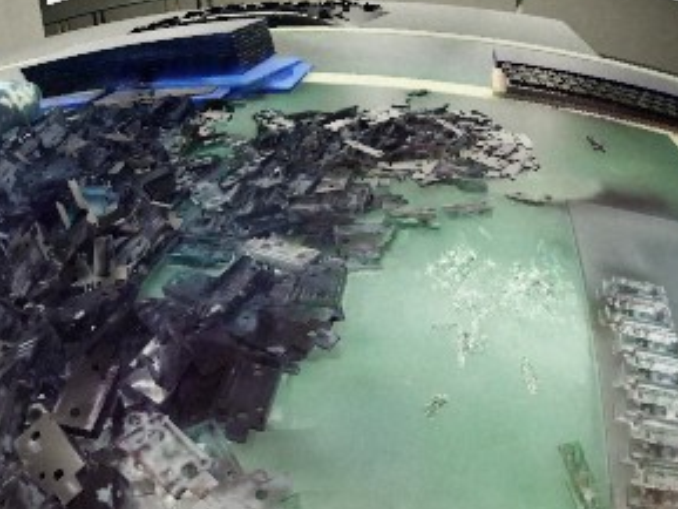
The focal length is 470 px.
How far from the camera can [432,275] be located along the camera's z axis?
230 mm

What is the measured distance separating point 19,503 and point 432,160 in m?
0.323

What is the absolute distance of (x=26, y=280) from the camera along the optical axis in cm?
19.9

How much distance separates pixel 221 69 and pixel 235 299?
0.395 metres

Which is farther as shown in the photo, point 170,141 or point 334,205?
point 170,141

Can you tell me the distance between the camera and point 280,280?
0.231m

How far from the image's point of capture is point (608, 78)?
23.21 inches

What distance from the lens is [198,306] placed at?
0.207m

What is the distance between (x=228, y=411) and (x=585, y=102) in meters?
0.488

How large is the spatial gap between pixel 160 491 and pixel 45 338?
0.071 meters

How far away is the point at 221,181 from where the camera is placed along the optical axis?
12.51 inches

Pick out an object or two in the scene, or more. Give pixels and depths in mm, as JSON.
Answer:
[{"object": "black tray", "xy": [116, 69], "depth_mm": 524}]

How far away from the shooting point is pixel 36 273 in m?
0.201

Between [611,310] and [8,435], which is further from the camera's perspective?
[611,310]

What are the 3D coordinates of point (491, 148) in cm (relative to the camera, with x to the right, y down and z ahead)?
(11.8, -8.5, 35.4)

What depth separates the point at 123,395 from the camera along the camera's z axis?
0.562 ft

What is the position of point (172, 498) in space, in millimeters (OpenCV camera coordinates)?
(-57, 80, 138)

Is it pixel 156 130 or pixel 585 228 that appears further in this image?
pixel 156 130
